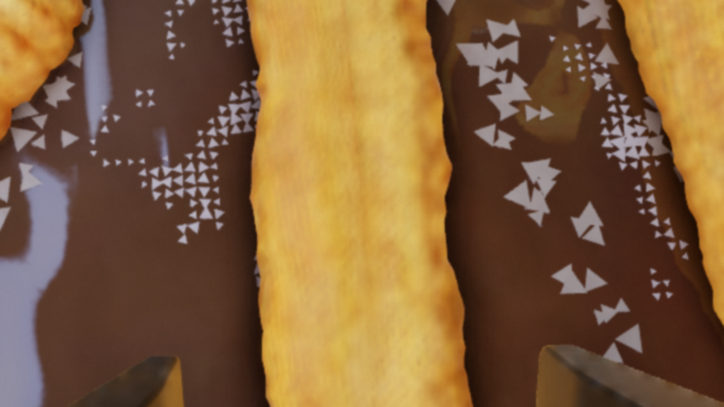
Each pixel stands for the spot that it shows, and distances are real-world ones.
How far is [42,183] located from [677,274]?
6.25 inches

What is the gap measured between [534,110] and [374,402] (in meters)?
0.09

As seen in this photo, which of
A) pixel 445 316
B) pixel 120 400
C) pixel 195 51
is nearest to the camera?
pixel 120 400

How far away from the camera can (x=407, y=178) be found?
0.584 ft

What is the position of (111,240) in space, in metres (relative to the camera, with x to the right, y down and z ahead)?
(-0.062, 0.009, 0.186)

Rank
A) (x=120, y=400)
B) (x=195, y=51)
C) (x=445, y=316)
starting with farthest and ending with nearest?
(x=195, y=51) > (x=445, y=316) > (x=120, y=400)

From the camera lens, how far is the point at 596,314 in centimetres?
19.2

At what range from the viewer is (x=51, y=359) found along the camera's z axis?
178mm

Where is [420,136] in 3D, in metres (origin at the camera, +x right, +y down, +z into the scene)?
(0.013, -0.015, 0.183)

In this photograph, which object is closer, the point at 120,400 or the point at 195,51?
the point at 120,400

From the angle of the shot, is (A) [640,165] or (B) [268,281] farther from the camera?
(A) [640,165]

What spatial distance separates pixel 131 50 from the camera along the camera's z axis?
0.20 m

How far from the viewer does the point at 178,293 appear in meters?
0.18

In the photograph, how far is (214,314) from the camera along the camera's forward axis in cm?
18.4

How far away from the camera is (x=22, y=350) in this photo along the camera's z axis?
0.18m

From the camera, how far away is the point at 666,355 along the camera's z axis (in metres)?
0.19

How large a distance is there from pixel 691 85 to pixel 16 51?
16.3 centimetres

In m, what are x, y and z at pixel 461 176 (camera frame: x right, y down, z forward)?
(0.025, -0.007, 0.197)

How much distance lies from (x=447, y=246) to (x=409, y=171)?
0.03 meters

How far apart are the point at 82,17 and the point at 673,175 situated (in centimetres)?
15.7

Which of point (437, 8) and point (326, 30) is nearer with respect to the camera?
point (326, 30)

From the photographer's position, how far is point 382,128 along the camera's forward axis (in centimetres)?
18.0

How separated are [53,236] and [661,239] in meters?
0.15
